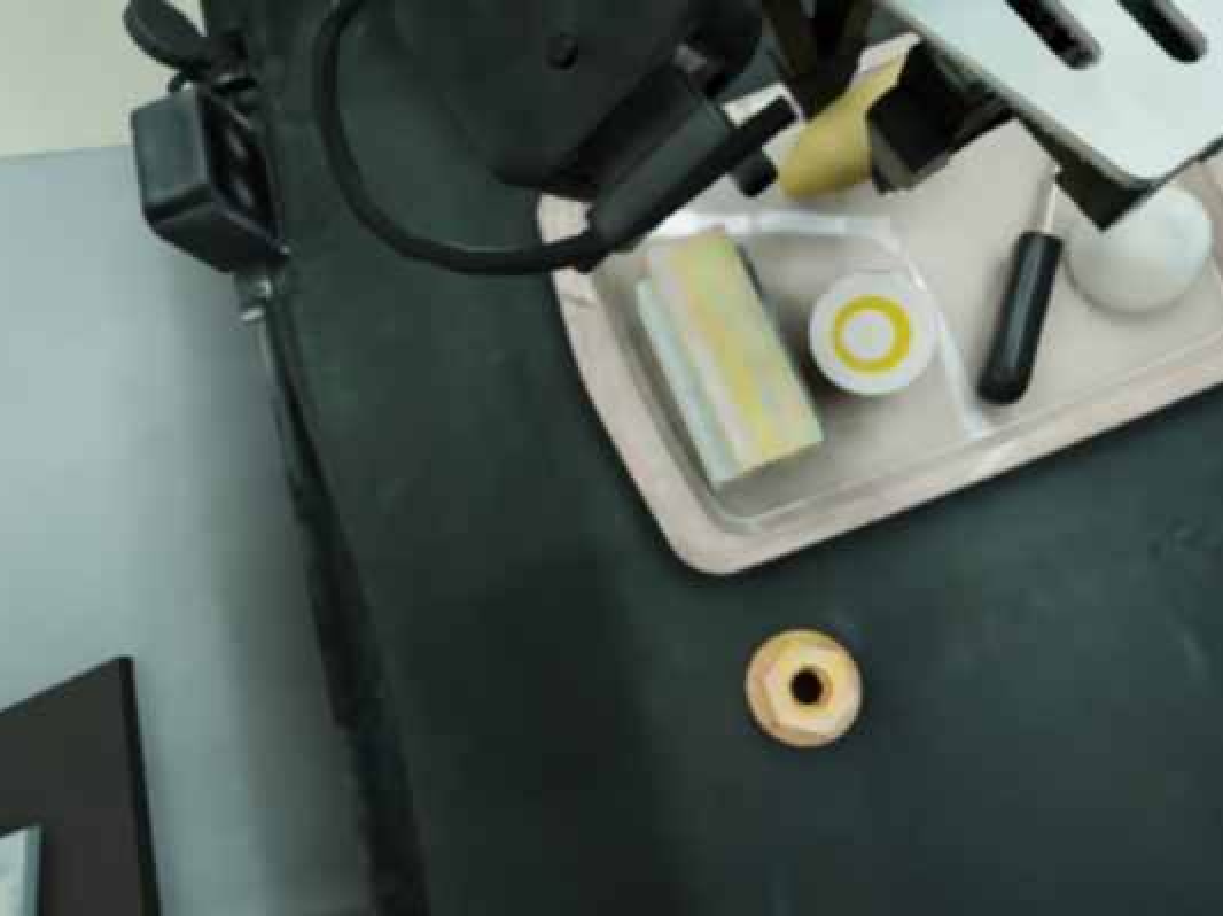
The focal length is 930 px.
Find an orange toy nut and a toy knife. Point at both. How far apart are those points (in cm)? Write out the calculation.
Orange toy nut: pixel (824, 650), depth ≈ 27.6 cm
Toy knife: pixel (1013, 373), depth ≈ 28.2 cm
Offset in the image plane ≈ 10.2 cm
Depth offset = 28.2 − 27.6 = 0.6 cm
Straight-line distance = √(offset in the image plane² + depth offset²) = √(10.2² + 0.6²) = 10.2 cm
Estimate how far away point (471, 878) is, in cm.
28.3
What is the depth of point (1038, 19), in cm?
18.2
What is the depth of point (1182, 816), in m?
0.271
